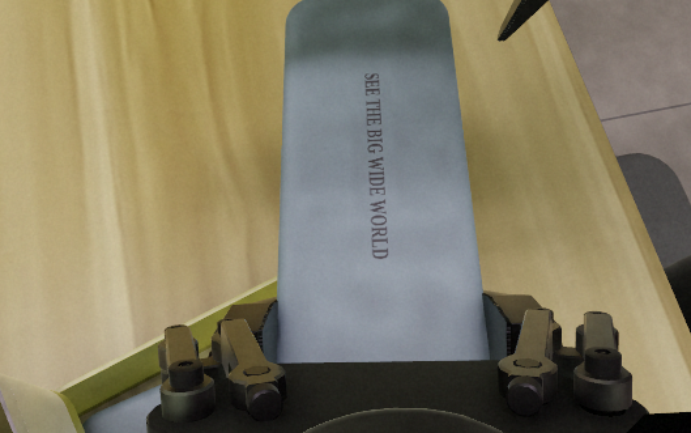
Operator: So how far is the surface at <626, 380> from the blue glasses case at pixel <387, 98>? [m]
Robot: Close to 0.151 m.
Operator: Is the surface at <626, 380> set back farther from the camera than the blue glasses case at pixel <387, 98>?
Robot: No.
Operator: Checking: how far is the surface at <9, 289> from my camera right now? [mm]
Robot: Close to 347 mm.
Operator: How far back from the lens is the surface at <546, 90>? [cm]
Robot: Somewhere near 42.3 cm.
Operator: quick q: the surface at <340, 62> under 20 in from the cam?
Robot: Yes.
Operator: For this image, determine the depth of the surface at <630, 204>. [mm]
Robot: That's 402 mm.
